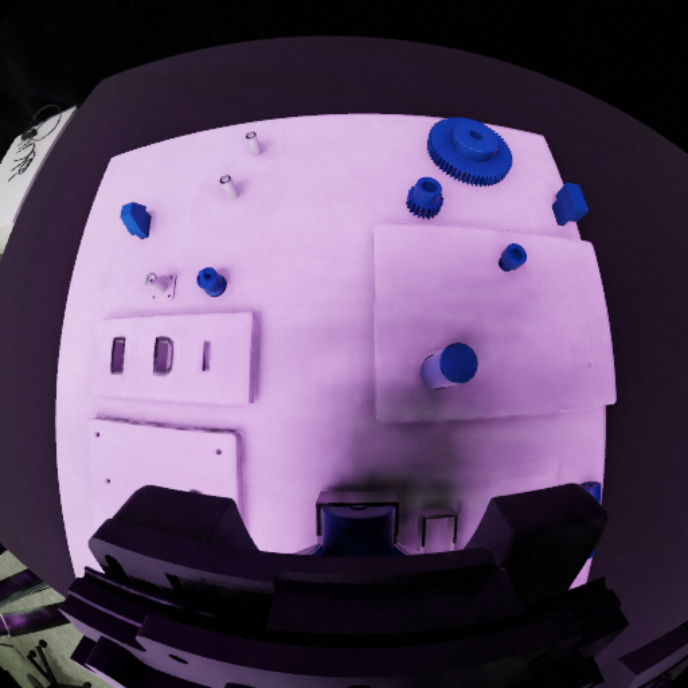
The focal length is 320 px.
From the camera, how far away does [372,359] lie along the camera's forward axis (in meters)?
0.171

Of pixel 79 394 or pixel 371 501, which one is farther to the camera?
pixel 79 394

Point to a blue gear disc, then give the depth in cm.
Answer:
(460, 155), 18.2 cm

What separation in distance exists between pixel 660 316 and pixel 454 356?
0.222 m

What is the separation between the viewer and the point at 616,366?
169mm

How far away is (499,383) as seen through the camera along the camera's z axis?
152mm

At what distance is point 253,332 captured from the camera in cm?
17.0

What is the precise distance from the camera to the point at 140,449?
157mm

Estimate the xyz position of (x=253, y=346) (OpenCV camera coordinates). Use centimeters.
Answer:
(-4.9, 0.1, 16.9)

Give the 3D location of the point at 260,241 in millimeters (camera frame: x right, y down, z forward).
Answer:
(-51, -62, 186)

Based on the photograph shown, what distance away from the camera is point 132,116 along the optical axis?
0.230m

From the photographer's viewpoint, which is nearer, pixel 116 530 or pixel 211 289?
pixel 116 530

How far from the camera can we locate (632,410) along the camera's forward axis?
0.163 meters

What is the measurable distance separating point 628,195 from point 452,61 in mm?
214

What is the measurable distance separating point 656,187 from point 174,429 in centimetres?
47.0

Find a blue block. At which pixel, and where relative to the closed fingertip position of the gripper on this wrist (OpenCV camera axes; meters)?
(566, 207), offset (0.140, -0.189, 0.031)

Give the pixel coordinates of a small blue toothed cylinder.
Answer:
(432, 200)

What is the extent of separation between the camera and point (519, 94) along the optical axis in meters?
0.216

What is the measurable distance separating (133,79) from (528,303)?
485 millimetres

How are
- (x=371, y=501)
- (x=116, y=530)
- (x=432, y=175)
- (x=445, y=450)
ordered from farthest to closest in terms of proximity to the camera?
(x=432, y=175) > (x=445, y=450) > (x=371, y=501) > (x=116, y=530)
